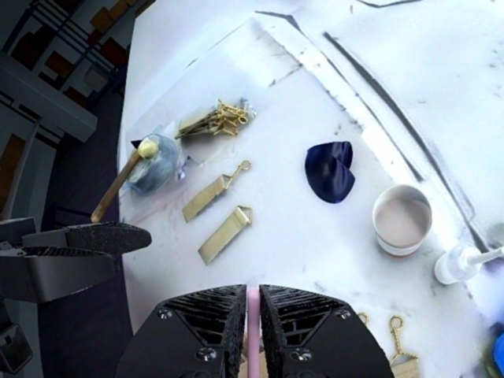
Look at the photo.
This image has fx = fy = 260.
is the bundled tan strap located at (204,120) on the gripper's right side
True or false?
false
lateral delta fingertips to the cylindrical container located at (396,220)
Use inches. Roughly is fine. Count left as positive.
-6
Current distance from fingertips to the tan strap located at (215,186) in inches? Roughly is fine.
13
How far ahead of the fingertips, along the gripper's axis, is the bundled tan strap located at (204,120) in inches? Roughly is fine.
15
